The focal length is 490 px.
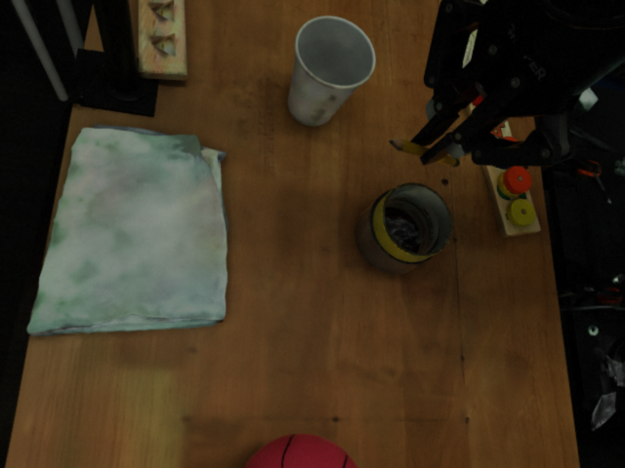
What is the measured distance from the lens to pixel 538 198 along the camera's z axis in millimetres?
662

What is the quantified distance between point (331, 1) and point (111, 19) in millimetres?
332

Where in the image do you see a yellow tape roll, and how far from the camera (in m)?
(413, 190), 0.544 m

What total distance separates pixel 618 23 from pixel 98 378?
47.8 cm

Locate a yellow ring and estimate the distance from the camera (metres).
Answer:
[523,220], 0.616 metres

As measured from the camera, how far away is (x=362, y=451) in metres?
0.508

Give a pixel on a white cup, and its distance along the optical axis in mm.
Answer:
(337, 67), 583 mm

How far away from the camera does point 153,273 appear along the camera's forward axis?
49.1cm

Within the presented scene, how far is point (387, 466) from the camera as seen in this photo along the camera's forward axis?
510mm

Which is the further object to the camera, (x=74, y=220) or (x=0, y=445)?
(x=0, y=445)

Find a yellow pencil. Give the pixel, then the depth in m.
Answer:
(406, 144), 0.337 m

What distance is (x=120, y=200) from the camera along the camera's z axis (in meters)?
0.500

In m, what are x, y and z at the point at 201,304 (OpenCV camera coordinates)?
(-0.112, 0.072, 0.496)

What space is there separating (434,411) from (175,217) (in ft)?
1.150

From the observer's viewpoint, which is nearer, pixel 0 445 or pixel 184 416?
pixel 184 416

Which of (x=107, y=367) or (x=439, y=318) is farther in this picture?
(x=439, y=318)

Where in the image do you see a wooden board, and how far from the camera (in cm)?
[156, 19], 56.9 cm

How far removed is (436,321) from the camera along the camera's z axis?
1.875ft

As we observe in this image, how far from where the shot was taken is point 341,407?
51.6 centimetres

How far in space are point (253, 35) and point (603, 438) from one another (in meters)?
1.611

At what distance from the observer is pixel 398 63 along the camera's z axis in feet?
2.189

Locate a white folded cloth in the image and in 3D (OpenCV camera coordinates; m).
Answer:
(104, 244), at (-0.206, 0.010, 0.484)

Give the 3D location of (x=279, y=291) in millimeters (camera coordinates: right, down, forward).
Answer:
(-36, 62, 535)
